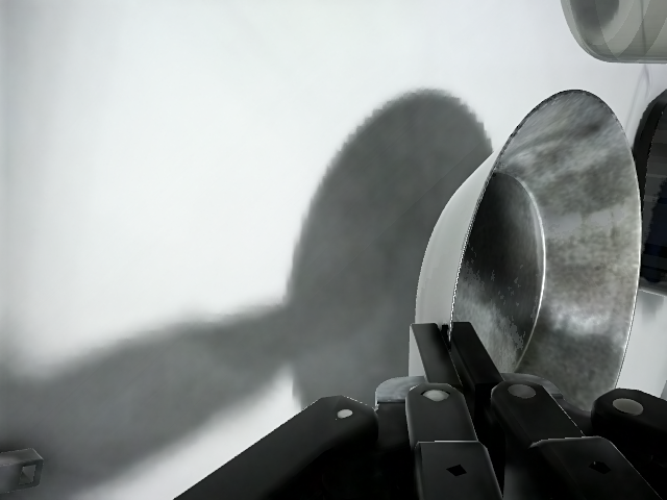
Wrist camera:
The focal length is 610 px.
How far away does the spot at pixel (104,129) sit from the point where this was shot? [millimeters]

137

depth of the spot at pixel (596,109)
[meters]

0.202

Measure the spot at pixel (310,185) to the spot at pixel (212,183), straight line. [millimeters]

37

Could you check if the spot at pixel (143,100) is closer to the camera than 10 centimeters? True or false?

False.

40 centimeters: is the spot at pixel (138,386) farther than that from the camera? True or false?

False.

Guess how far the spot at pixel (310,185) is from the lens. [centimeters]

18.8

